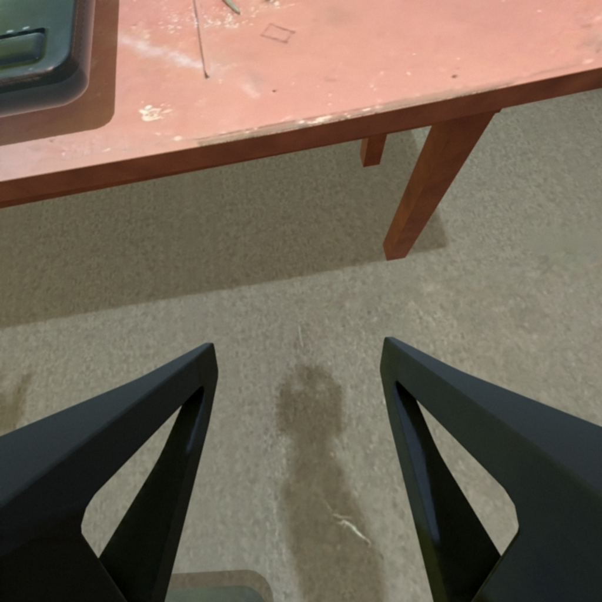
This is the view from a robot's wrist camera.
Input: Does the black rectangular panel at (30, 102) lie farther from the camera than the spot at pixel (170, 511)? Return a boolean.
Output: True
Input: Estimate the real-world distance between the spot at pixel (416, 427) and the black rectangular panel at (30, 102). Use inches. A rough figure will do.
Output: 13 inches
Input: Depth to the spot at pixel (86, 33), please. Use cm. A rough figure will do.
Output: 23 centimeters
